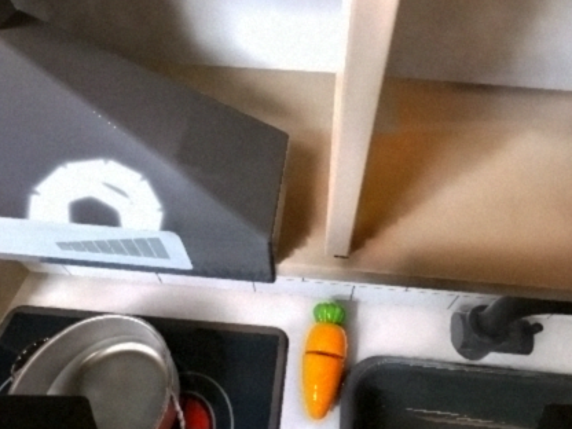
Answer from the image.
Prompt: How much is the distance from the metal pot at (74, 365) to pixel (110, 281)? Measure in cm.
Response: Somewhere around 8.5 cm.

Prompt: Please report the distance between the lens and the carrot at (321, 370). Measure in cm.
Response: The carrot at (321, 370) sits about 33.1 cm away.

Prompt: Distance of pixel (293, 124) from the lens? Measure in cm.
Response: It's 16.8 cm away.

